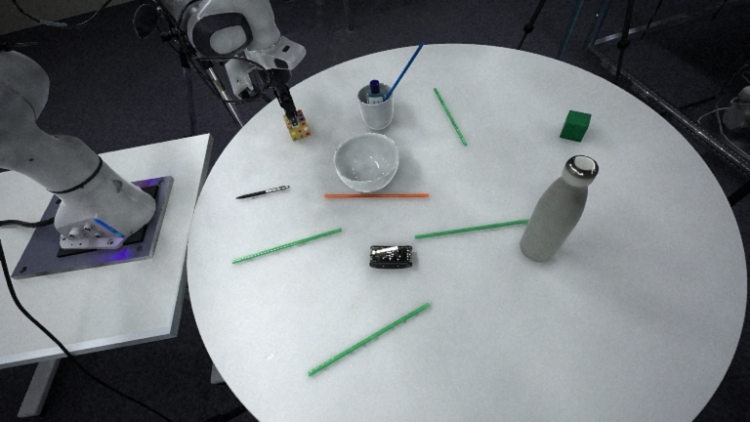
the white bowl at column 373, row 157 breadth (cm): 15
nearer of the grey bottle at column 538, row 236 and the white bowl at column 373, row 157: grey bottle
